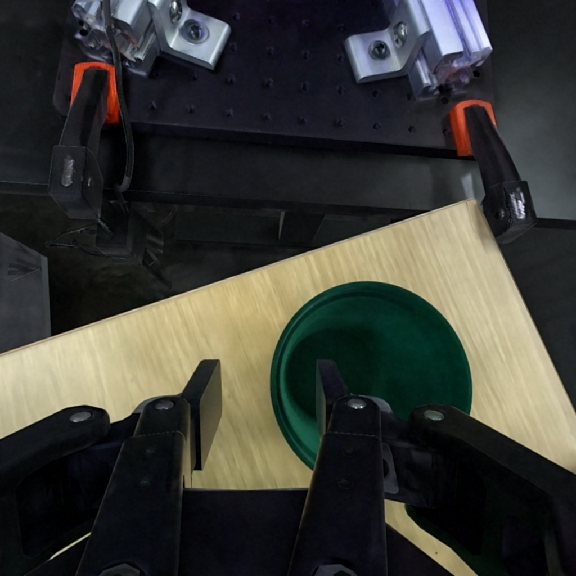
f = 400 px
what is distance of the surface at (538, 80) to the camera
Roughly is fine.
31 centimetres.
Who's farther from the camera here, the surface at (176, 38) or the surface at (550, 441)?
The surface at (176, 38).
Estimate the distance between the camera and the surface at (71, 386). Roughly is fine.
21 centimetres.
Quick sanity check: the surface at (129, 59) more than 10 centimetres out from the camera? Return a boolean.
True
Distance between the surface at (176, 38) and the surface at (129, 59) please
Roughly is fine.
4 centimetres.
